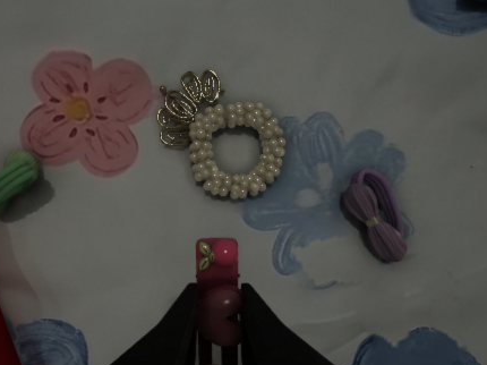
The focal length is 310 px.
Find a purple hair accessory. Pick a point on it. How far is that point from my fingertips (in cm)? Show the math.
Where the fingertips would meet: pixel (218, 296), depth ≈ 11.7 cm
Purple hair accessory: pixel (387, 235), depth ≈ 18.7 cm
Forward = object depth - fingertip depth = 18.7 - 11.7 = 7.0 cm
Right of the fingertips ≈ 10.1 cm
Down from the fingertips ≈ -2.1 cm
Distance = √(forward² + right² + down²) = √(7.0² + 10.1² + (-2.1)²) = 12.5 cm
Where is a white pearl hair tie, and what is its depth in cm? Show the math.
Position in the image: (264, 173)
Opposite edges: (190, 158), (251, 103)
Span in pixels = √((251 - 190)² + (158 - 103)²) = 82 px
Real span ≈ 4.9 cm
Depth = focal length · real span / span in pixels = 310 · 4.9 / 82 = 18.5 cm
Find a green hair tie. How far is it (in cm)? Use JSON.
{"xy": [15, 171], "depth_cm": 16.6}
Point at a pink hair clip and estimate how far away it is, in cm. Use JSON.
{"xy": [224, 320], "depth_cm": 10.7}
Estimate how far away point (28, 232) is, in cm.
19.9
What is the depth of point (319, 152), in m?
0.201
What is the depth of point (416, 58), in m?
0.196
